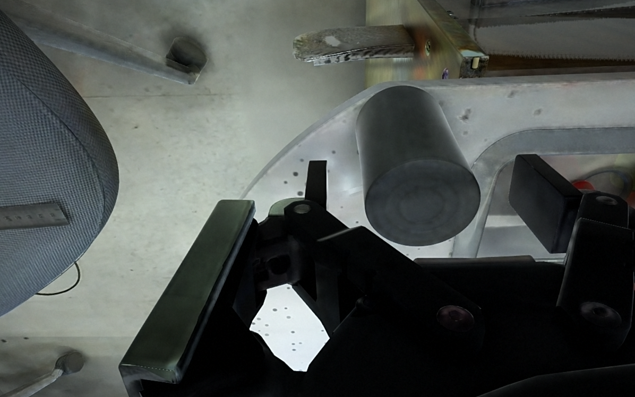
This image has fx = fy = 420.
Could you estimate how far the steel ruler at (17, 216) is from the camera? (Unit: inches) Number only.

14.3

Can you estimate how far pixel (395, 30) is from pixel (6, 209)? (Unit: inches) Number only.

14.0

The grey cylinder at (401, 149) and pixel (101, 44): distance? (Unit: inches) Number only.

24.0

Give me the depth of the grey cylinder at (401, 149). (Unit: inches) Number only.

5.8

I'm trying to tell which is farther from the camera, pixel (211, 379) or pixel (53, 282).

pixel (53, 282)

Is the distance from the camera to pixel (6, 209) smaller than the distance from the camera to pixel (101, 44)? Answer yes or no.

Yes.

